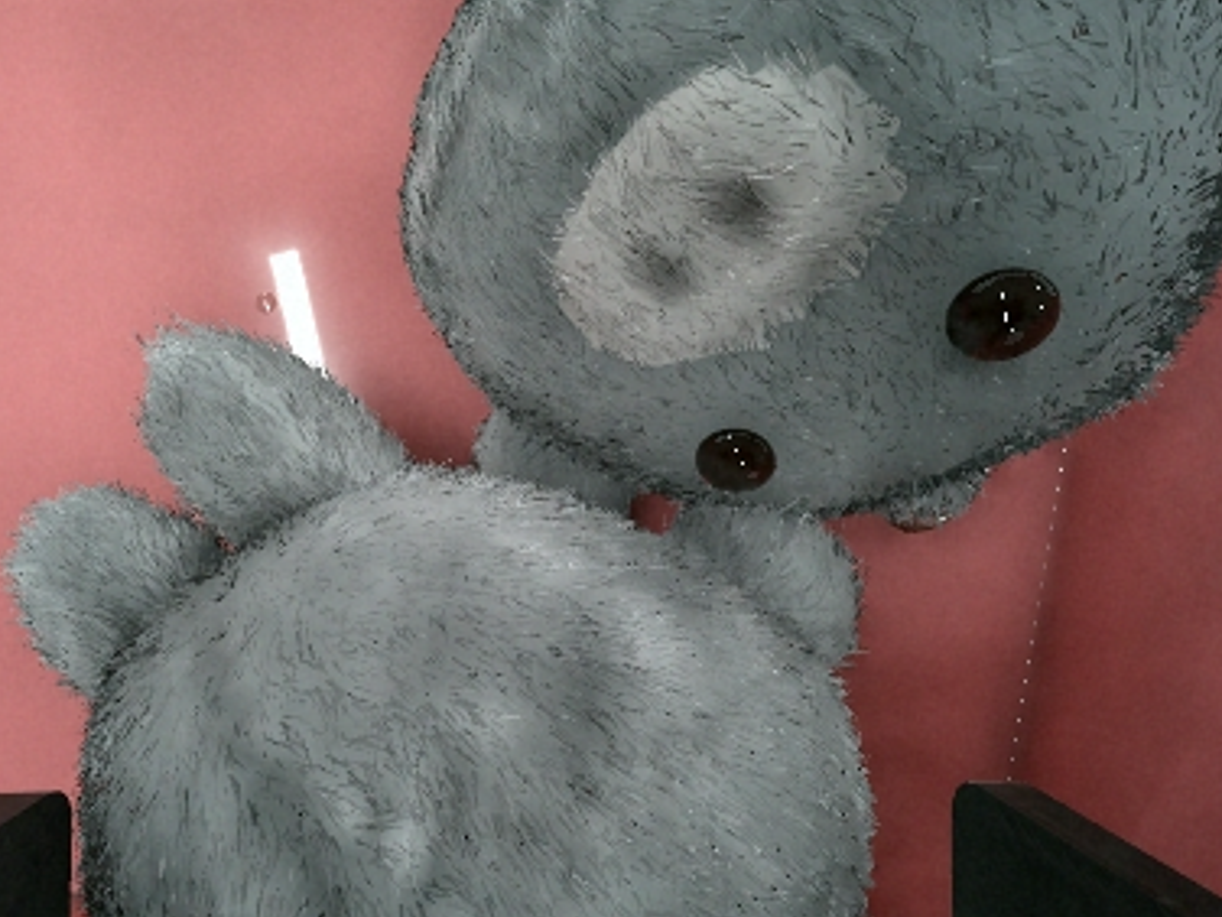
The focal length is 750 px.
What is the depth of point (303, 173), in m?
0.14
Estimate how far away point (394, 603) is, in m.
0.07
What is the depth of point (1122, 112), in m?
0.06
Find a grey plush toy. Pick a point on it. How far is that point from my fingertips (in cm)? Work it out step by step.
Where the fingertips would meet: pixel (500, 821), depth ≈ 8.5 cm
Grey plush toy: pixel (362, 691), depth ≈ 6.8 cm
Ahead = object depth - fingertip depth = 6.8 - 8.5 = -1.7 cm
Right of the fingertips ≈ -1.2 cm
Down from the fingertips ≈ -2.0 cm
Straight-line distance = √(ahead² + right² + down²) = √((-1.7)² + (-1.2)² + (-2.0)²) = 2.9 cm
